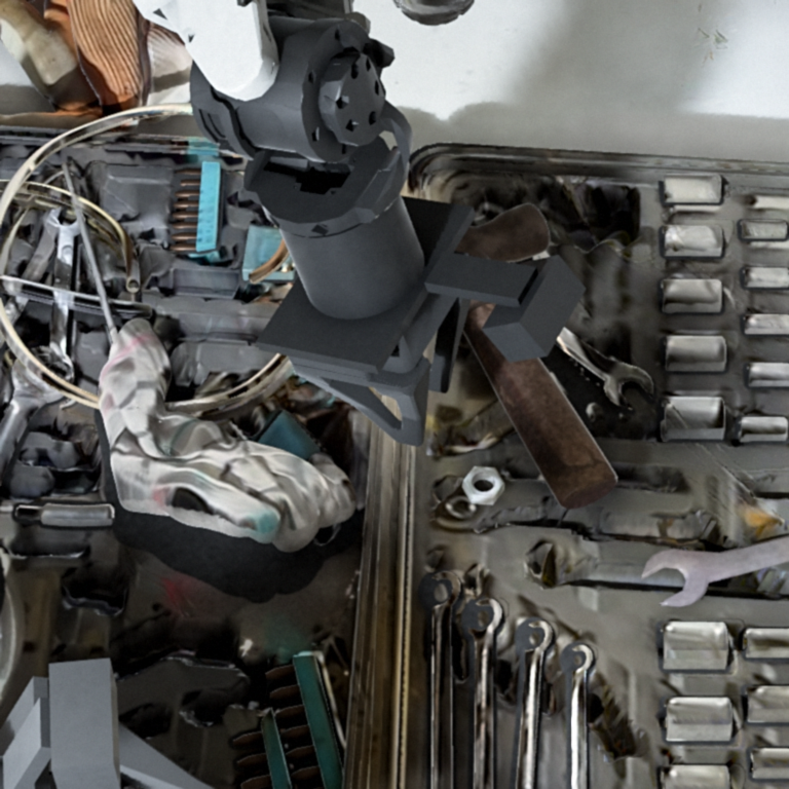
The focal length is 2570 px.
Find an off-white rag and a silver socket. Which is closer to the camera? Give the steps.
Off-white rag: pixel (300, 496), depth ≈ 124.8 cm
Silver socket: pixel (710, 240), depth ≈ 138.2 cm
Compare the depths: 124.8 < 138.2
Closer to the camera: off-white rag
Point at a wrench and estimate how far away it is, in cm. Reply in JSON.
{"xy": [61, 234], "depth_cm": 138.1}
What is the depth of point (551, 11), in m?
1.523
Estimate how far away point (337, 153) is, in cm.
110.3
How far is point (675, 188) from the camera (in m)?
1.401
